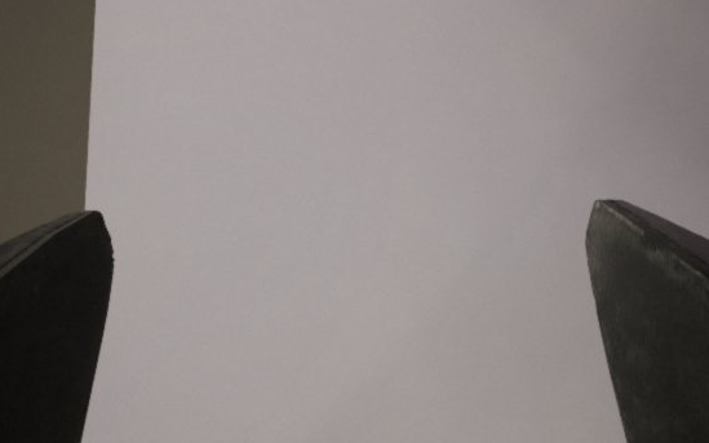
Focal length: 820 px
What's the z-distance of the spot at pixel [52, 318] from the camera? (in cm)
~12.5 cm
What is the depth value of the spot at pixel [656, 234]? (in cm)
~12.1 cm
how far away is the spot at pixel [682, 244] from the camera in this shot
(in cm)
~11.5 cm
